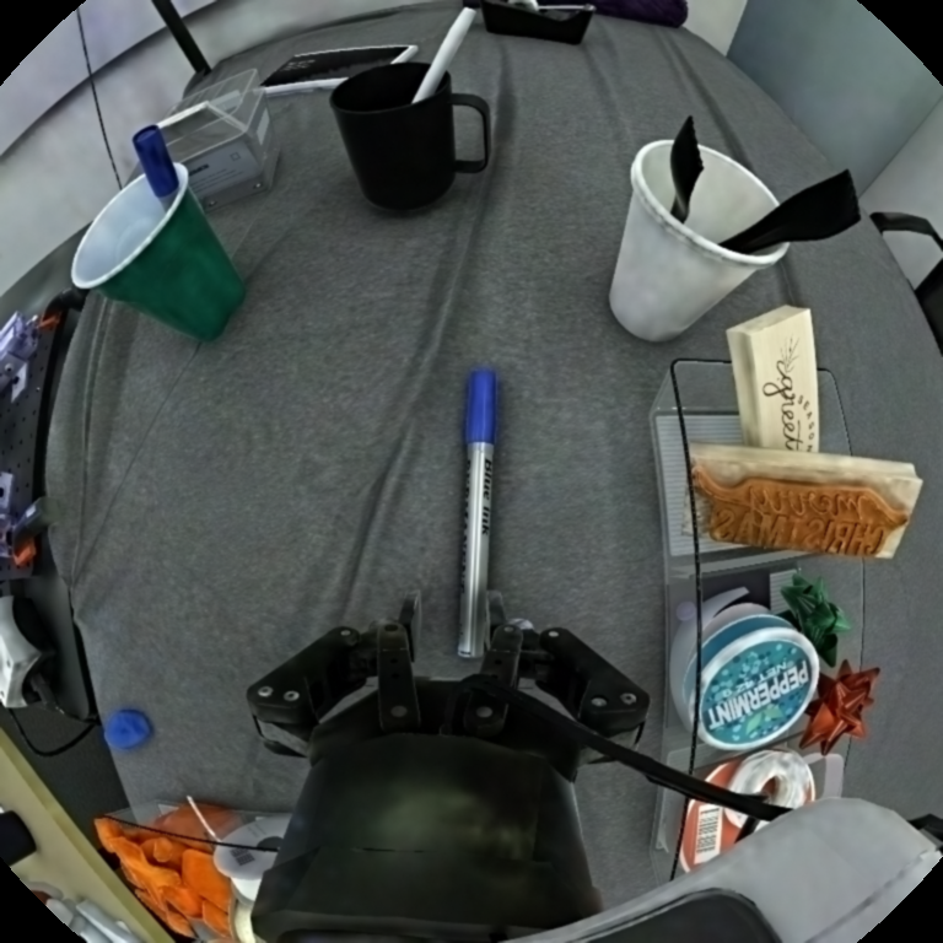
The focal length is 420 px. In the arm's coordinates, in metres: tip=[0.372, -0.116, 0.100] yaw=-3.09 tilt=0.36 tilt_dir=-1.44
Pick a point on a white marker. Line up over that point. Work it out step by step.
White marker: at (430, 85)
Spot straight below the gripper: (456, 603)
Offset right in the picture ~ -0.015 m
Offset up in the picture ~ 0.321 m
Picture right, in the arm's axes = (cos(yaw), sin(yaw)) = (cos(-3.09), sin(-3.09)) = (-0.999, -0.052)
Picture up, in the arm's axes = (-sin(yaw), cos(yaw)) = (0.052, -0.999)
Move = offset right * picture right + offset up * picture up = -0.015 * (-0.999, -0.052) + 0.321 * (0.052, -0.999) = (0.032, -0.320) m
Goal = tip + move = (0.372, -0.116) + (0.032, -0.320) = (0.404, -0.436) m
Length of the move = sqrt(0.032**2 + (-0.320)**2) = 0.322 m
Already lined up (within 0.02 m)? 0.322 >= 0.02, so no
